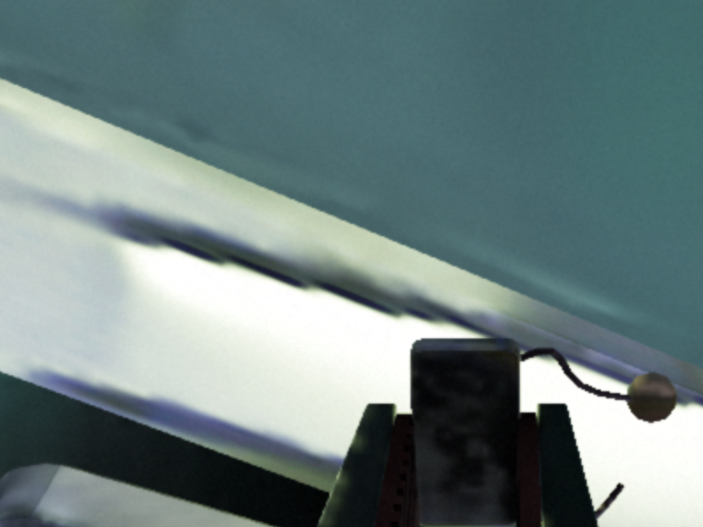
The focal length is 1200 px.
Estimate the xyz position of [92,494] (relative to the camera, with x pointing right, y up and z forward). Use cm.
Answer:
(-4.5, -4.1, 21.5)

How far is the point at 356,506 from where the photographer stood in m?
0.152

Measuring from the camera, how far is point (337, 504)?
0.153 m

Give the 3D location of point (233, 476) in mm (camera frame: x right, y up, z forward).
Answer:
(-26, -47, 266)

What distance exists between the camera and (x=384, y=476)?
0.161 meters

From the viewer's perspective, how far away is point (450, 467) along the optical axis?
7.01 inches

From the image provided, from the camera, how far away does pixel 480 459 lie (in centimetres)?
17.7

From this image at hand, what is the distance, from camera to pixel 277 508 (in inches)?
10.58

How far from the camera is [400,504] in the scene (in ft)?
0.504

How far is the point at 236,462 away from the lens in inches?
10.35

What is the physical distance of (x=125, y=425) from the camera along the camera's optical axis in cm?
26.3
